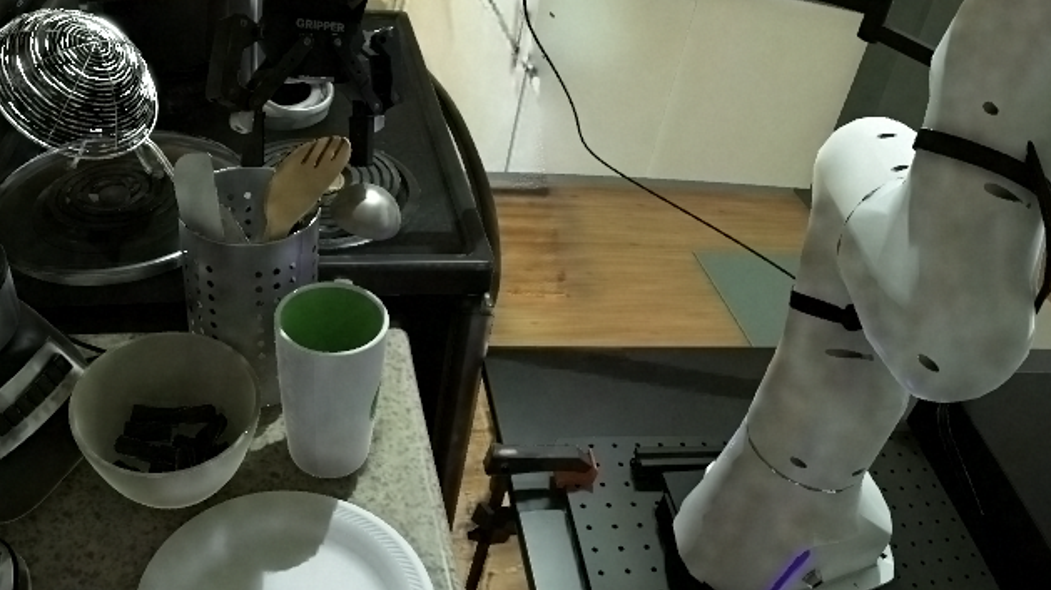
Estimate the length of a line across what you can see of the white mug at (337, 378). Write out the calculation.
Actual span ≈ 7.8 cm
Edge pixels: (279, 378), (380, 378)
Span in the image = 380 - 279 = 101 px
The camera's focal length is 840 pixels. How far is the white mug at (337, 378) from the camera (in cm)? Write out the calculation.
Distance = focal length * actual span / span in the image = 840 * 7.8 / 101 = 64.9 cm
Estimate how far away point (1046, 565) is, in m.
0.746
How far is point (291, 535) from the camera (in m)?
0.627
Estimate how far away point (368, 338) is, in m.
0.658
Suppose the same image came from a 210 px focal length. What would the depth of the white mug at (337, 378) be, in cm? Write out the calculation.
Distance = focal length * actual span / span in the image = 210 * 7.8 / 101 = 16.2 cm
